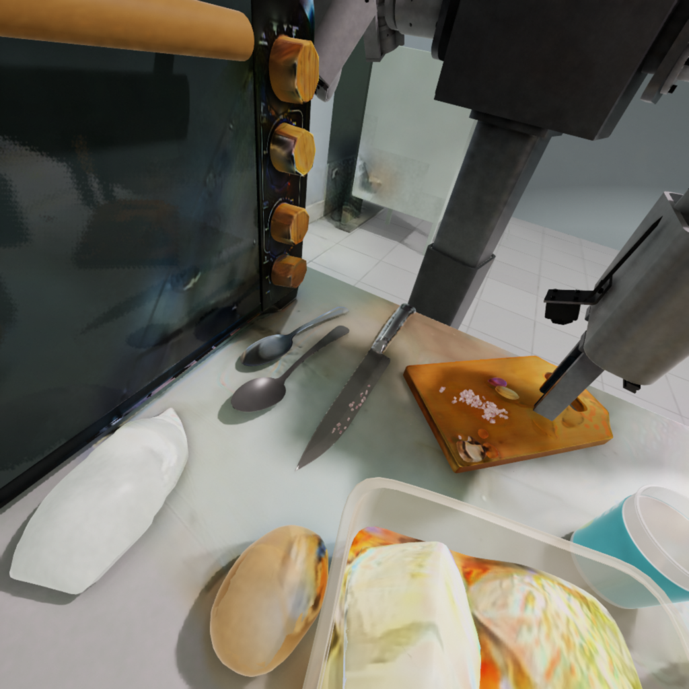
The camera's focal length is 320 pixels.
closer one (the point at (311, 459), the white packet at (127, 483)):
the white packet at (127, 483)
farther from viewpoint the potato at (287, 562) vs the food scrap at (469, 453):
the food scrap
depth of the point at (688, 566):
24 centimetres
farther one between the grey spoon at (263, 354) and the point at (190, 114):
the grey spoon at (263, 354)
closer to camera (the large kitchen knife at (340, 405) vs the point at (70, 53)):
the point at (70, 53)
